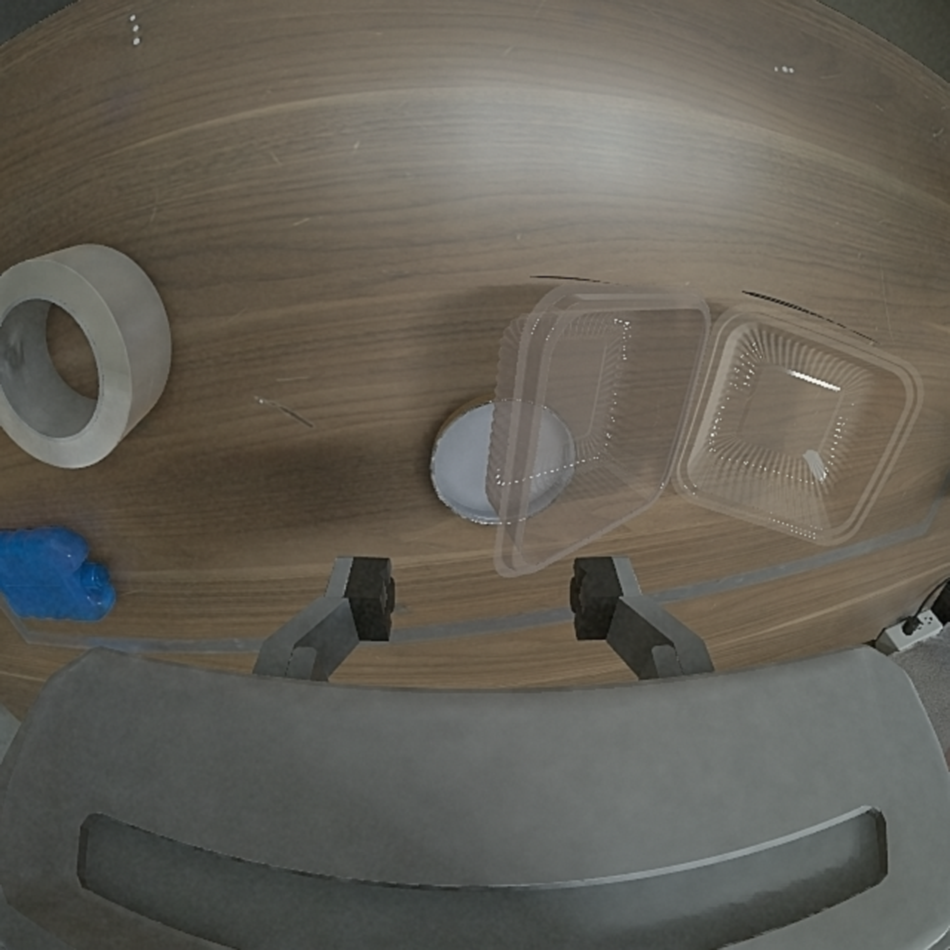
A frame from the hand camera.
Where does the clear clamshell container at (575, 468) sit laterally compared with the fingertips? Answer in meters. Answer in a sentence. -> Measured left/right from the fingertips, the clear clamshell container at (575, 468) sits 0.06 m to the right.
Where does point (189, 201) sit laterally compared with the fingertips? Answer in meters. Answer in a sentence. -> Measured left/right from the fingertips, point (189, 201) sits 0.15 m to the left.
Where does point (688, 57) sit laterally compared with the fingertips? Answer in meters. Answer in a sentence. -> Measured left/right from the fingertips, point (688, 57) sits 0.11 m to the right.
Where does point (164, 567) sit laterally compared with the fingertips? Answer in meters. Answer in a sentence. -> Measured left/right from the fingertips, point (164, 567) sits 0.24 m to the left.
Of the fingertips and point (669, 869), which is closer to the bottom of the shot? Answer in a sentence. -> Point (669, 869) is nearer the bottom of the shot than the fingertips.
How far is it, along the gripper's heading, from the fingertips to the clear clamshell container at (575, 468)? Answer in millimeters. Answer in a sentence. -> Depth-wise, along the approach, the clear clamshell container at (575, 468) lies in front of the fingers by 140 mm.
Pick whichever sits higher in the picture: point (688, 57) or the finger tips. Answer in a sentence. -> In the picture, point (688, 57) appears higher than the finger tips.
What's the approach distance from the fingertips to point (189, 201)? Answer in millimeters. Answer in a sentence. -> In the pointing direction, the distance still to close between the jaws and point (189, 201) is 137 mm.
